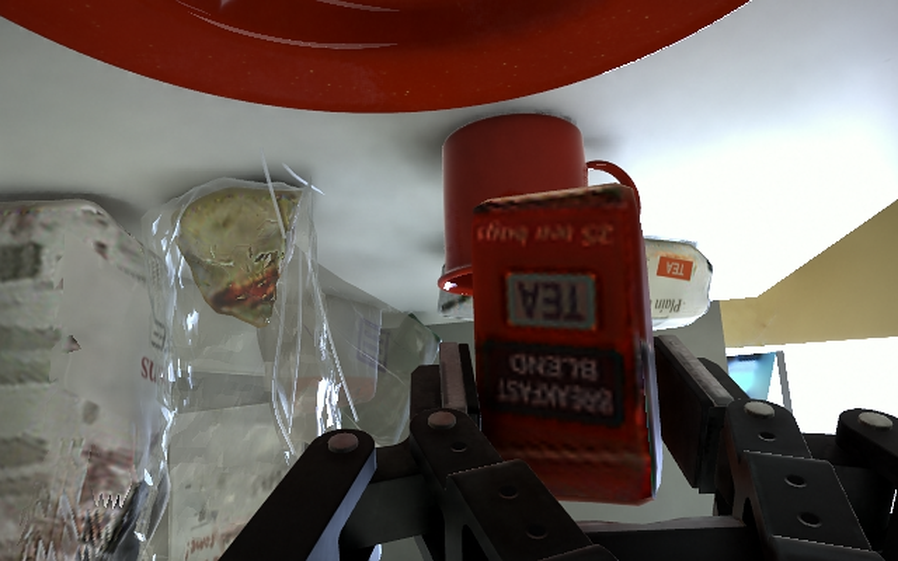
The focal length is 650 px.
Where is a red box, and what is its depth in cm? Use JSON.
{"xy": [531, 327], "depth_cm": 14.1}
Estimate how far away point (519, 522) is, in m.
0.09
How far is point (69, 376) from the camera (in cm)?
38.8
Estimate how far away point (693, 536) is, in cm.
9.5
